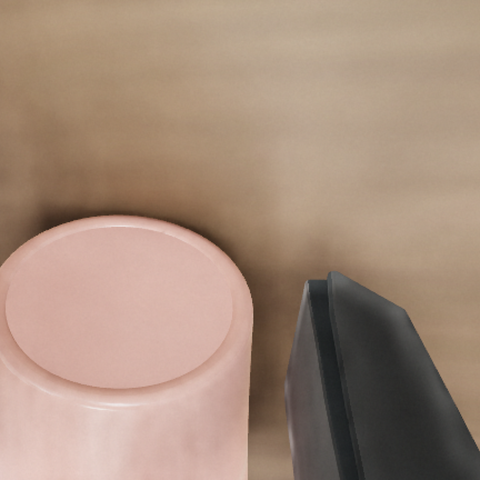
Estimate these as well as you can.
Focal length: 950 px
The remaining forward travel before the fingers are even with the spot at (x=443, y=260) is 10 millimeters.
To center on the spot at (x=443, y=260), the arm must translate right.
The spot at (x=111, y=181) is located 22 millimeters from the end effector's fingertips.
